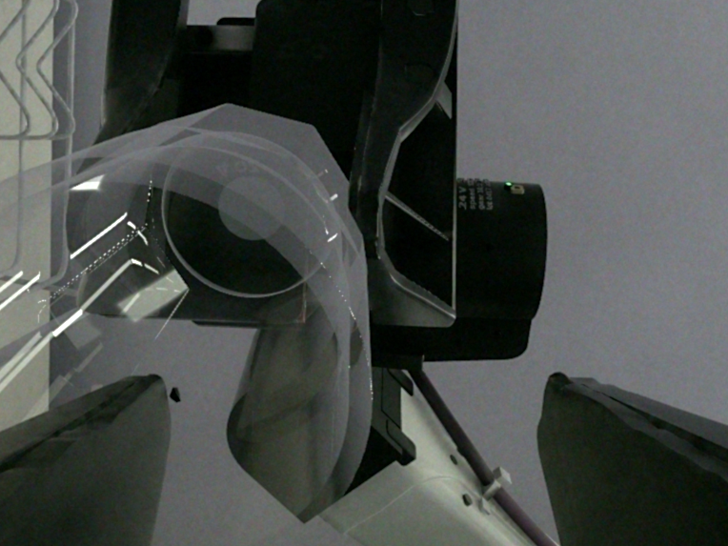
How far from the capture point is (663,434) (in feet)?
0.249

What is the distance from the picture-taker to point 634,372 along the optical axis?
2.522ft

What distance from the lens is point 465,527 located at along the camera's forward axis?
14.80 inches

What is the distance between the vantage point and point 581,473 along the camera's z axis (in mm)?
95

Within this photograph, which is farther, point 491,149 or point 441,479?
point 491,149

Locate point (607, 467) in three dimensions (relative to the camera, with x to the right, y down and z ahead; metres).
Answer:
(0.025, 0.020, 0.086)

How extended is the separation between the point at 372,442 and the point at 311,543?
0.494m

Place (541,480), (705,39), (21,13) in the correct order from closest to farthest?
(21,13) → (705,39) → (541,480)

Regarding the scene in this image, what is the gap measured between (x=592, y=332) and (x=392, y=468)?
0.453 meters

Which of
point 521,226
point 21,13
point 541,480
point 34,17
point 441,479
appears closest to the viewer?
point 521,226

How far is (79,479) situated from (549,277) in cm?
71.1

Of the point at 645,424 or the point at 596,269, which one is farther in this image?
the point at 596,269

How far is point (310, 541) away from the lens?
80.0 cm

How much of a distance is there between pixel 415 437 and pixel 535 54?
0.457m

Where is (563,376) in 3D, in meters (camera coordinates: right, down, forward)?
(0.025, 0.013, 0.105)

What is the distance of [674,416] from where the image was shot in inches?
3.17

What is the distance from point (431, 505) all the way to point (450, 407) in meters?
0.413

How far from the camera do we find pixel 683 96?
2.392ft

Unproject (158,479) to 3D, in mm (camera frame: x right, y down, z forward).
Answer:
(-26, 26, 105)

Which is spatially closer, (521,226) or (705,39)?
(521,226)

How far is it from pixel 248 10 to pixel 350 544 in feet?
1.640

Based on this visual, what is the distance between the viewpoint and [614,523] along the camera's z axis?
3.35 inches

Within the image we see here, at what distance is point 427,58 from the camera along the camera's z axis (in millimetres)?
224
